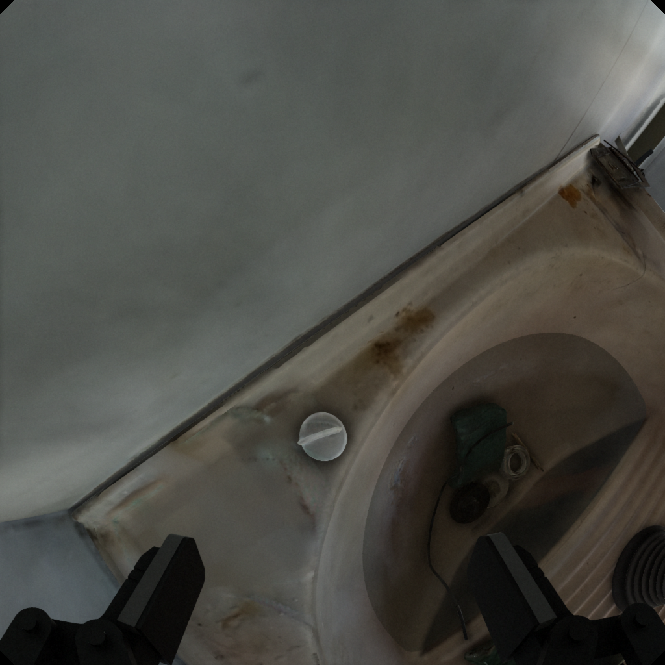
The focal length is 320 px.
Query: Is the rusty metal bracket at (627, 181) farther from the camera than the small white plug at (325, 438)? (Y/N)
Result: Y
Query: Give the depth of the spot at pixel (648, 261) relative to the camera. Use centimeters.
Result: 19.2 cm
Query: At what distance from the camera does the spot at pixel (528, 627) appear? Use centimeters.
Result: 3.9 cm
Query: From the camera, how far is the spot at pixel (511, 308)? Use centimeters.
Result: 25.3 cm
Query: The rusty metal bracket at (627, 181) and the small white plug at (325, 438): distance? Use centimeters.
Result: 37.2 cm
